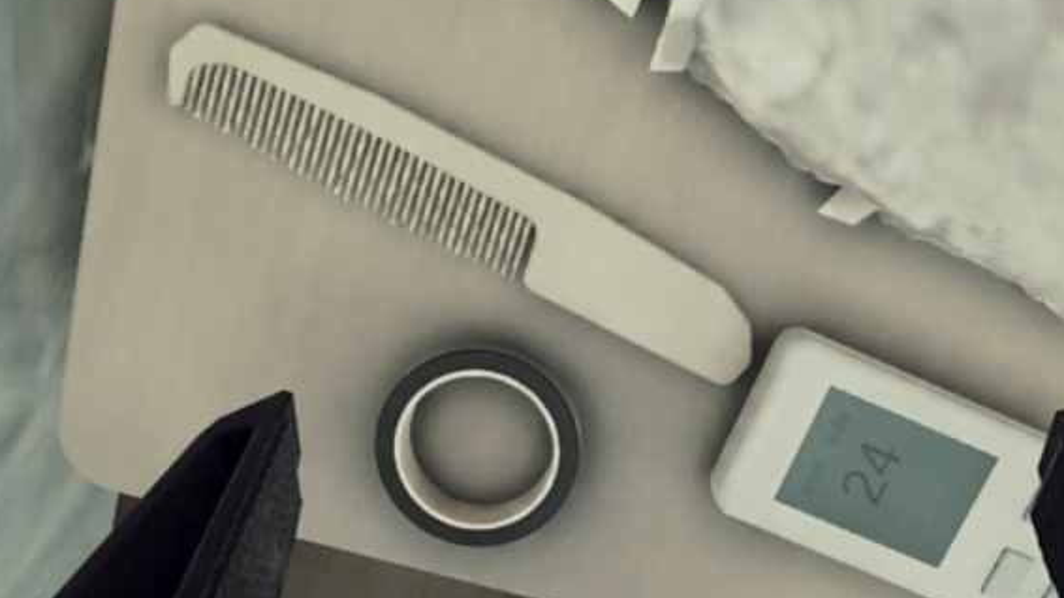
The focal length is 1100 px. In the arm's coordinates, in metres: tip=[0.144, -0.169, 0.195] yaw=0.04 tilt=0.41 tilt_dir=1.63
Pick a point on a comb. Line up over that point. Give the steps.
Comb: at (583, 241)
Spot straight below the gripper: (629, 267)
Offset right in the picture ≈ -0.013 m
Offset up in the picture ≈ 0.007 m
Picture right, in the arm's axes = (cos(yaw), sin(yaw)) = (cos(0.04), sin(0.04)) = (0.999, 0.040)
Picture up, in the arm's axes = (-sin(yaw), cos(yaw)) = (-0.040, 0.999)
Move = offset right * picture right + offset up * picture up = -0.013 * (0.999, 0.040) + 0.007 * (-0.040, 0.999) = (-0.013, 0.006) m
Goal = tip + move = (0.144, -0.169) + (-0.013, 0.006) = (0.131, -0.163) m
Distance to move = sqrt((-0.013)^2 + 0.006^2) = 0.014 m
Already lined up (within 0.02 m)? 0.014 < 0.02, so yes
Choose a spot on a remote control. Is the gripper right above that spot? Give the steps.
Remote control: at (907, 495)
Spot straight below the gripper: (629, 267)
Offset right in the picture ≈ 0.073 m
Offset up in the picture ≈ -0.055 m
Picture right, in the arm's axes = (cos(yaw), sin(yaw)) = (cos(0.04), sin(0.04)) = (0.999, 0.040)
Picture up, in the arm's axes = (-sin(yaw), cos(yaw)) = (-0.040, 0.999)
Move = offset right * picture right + offset up * picture up = 0.073 * (0.999, 0.040) + (-0.055) * (-0.040, 0.999) = (0.075, -0.052) m
Goal = tip + move = (0.144, -0.169) + (0.075, -0.052) = (0.219, -0.221) m
Distance to move = sqrt(0.075^2 + (-0.052)^2) = 0.091 m
Lined up (within 0.02 m)? 0.091 >= 0.02, so no
